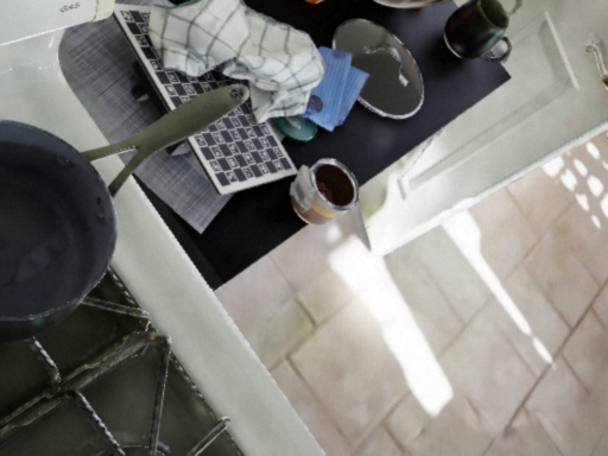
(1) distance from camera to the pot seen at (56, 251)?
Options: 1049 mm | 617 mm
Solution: 617 mm
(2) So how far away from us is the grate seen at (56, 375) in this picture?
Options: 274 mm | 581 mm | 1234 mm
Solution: 581 mm
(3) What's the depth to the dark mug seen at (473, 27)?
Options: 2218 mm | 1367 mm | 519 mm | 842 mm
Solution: 1367 mm
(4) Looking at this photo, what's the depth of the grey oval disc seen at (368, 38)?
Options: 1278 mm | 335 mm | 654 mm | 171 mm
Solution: 1278 mm
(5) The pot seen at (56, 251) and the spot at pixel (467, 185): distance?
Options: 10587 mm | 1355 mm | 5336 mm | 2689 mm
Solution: 1355 mm
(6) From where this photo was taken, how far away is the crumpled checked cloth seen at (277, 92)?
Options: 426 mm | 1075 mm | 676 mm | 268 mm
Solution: 1075 mm
